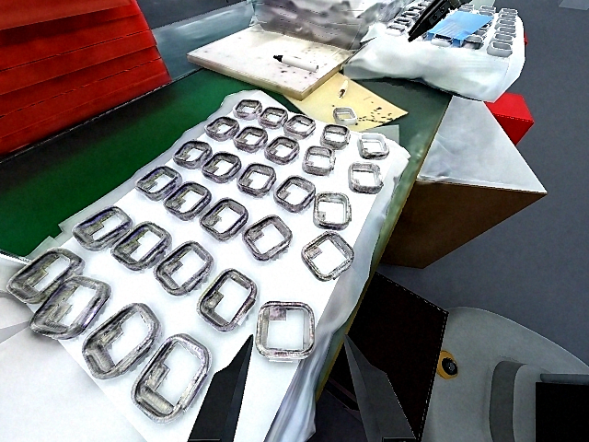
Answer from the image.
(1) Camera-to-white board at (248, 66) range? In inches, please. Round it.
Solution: 20 inches.
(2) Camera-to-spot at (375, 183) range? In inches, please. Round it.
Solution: 11 inches.
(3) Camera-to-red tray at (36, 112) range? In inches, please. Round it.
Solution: 14 inches.
